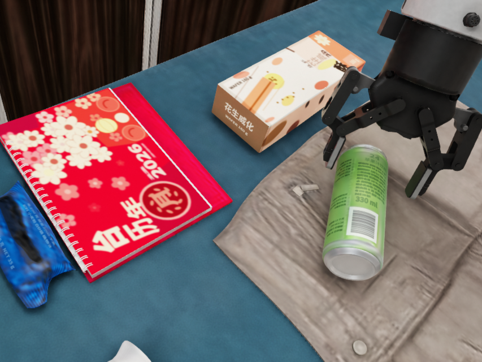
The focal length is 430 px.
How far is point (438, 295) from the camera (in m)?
0.442
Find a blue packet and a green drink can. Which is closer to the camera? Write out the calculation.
Blue packet: at (30, 246), depth ≈ 38.1 cm
Green drink can: at (355, 167), depth ≈ 46.3 cm
Comparison: 38.1 < 46.3
Closer to the camera: blue packet
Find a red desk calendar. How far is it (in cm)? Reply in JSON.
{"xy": [130, 155], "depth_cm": 47.3}
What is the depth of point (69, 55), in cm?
112.7
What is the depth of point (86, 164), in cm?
45.5
